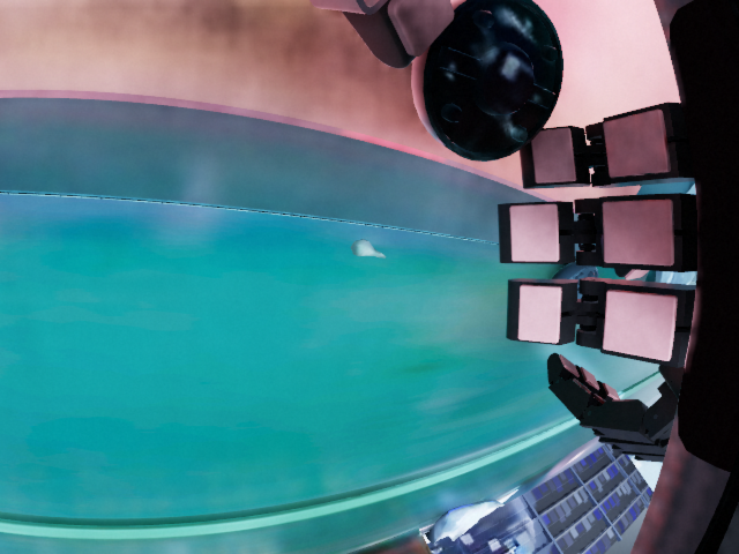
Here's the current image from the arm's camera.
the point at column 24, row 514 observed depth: 24.9 cm
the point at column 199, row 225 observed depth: 16.8 cm
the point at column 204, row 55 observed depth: 12.1 cm
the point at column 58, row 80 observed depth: 9.8 cm
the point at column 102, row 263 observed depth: 15.6 cm
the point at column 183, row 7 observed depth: 10.5 cm
